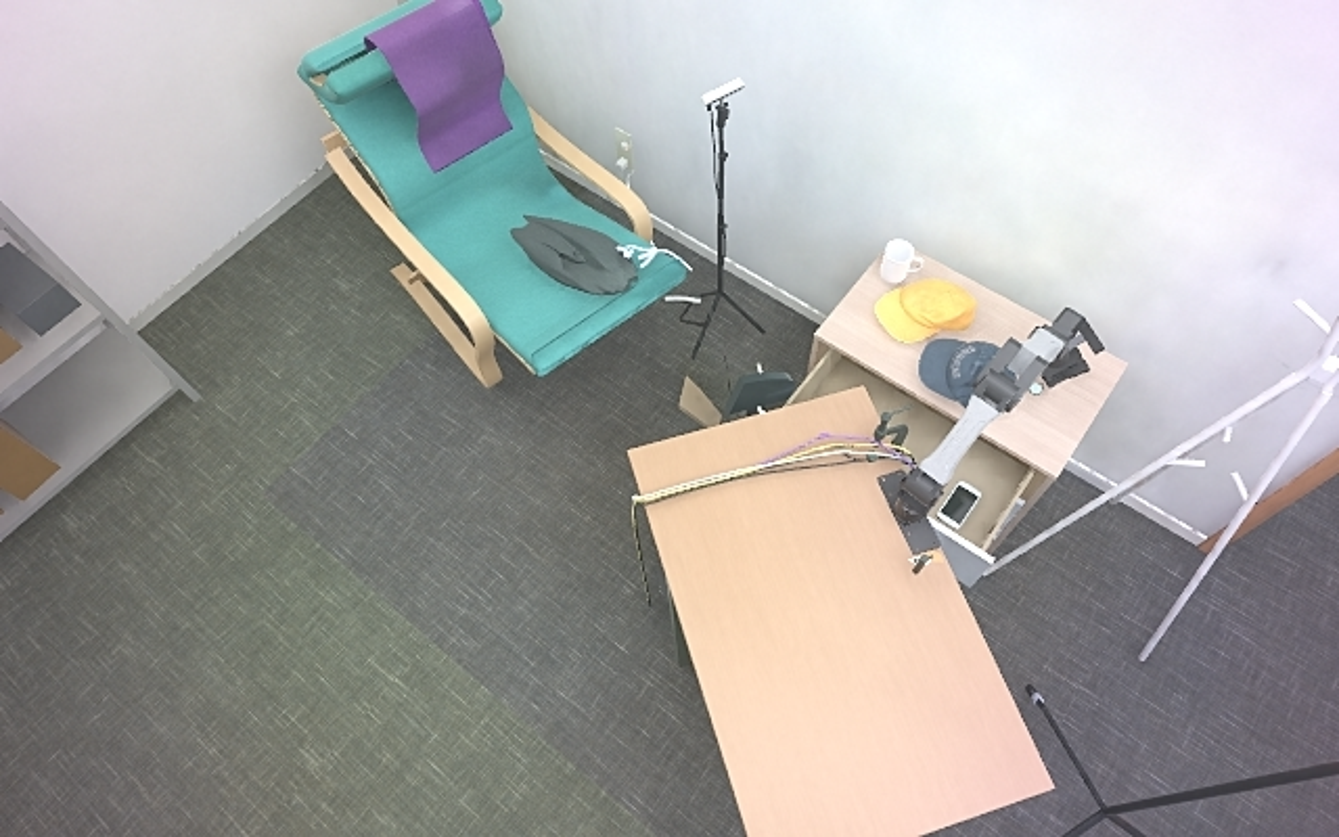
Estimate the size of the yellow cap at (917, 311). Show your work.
Actual size ≈ 23.8 cm
Endpoints: (881, 320), (972, 298)
Size in pixels = √((972 - 881)² + (320 - 298)²) = 94 px
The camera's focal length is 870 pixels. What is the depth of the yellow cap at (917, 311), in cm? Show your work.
Distance from the camera = focal length × actual size / size in pixels = 870 × 23.8 / 94 = 220.3 cm
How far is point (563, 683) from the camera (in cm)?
257.7
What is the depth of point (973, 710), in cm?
176.8
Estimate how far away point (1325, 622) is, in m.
2.581
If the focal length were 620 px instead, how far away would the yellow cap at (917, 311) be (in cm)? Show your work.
Distance from the camera = focal length × actual size / size in pixels = 620 × 23.8 / 94 = 157.0 cm
